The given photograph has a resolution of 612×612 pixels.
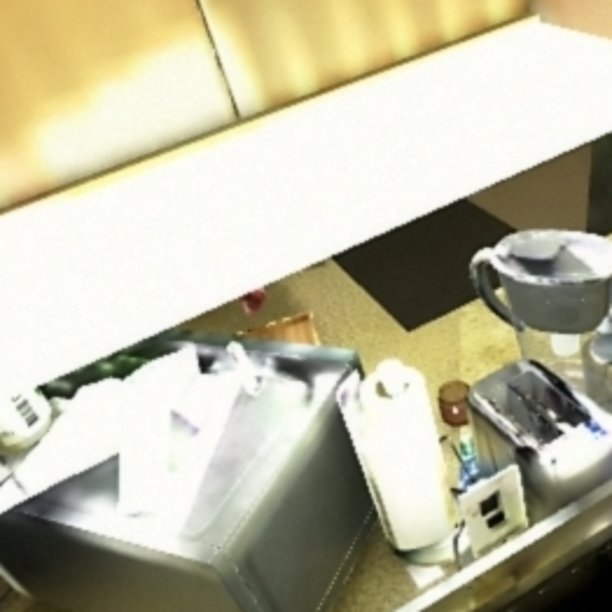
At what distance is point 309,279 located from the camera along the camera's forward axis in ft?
5.871

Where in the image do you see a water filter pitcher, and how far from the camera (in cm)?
(543,330), 112.7 cm

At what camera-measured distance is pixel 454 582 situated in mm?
870

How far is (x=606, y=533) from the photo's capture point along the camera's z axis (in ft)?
3.154

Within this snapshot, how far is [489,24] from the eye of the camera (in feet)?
2.930

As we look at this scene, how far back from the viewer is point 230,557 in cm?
78.7

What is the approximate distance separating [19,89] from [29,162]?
6.6 centimetres

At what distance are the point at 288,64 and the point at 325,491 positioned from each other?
0.510 m

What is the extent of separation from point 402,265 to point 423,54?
101.14 inches

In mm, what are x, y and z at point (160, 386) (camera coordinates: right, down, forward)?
(-171, 105, 943)

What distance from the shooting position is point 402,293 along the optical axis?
3216mm

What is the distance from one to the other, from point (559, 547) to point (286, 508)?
15.63 inches

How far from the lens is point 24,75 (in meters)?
0.760

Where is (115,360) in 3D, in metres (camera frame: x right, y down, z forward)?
(-0.267, 0.089, 1.140)

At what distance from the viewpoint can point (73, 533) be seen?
35.18 inches
